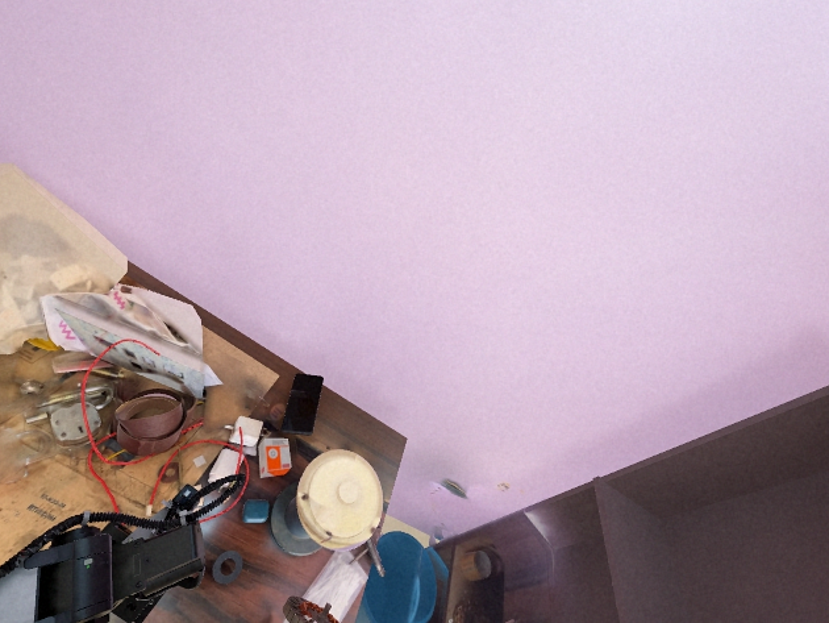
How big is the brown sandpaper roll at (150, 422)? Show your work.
Real span ~ 12.7 cm
Edges: (150, 388), (150, 454)
Span in pixels = 454 - 388 = 66 px
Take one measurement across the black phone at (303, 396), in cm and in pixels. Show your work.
Real span ~ 16.3 cm
Edges: (296, 434), (308, 374)
Span in pixels = sqrt((308 - 296)**2 + (434 - 374)**2) = 61 px
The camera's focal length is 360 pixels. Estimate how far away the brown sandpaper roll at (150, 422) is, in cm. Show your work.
Depth = focal length * real span / span in pixels = 360 * 12.7 / 66 = 69.3 cm
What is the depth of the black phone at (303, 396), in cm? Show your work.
Depth = focal length * real span / span in pixels = 360 * 16.3 / 61 = 96.2 cm
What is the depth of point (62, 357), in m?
0.742
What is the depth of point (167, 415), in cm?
68.2
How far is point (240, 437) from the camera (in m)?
0.800
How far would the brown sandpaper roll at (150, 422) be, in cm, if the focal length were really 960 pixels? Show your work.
Depth = focal length * real span / span in pixels = 960 * 12.7 / 66 = 184.7 cm
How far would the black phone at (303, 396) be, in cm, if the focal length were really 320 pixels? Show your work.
Depth = focal length * real span / span in pixels = 320 * 16.3 / 61 = 85.5 cm
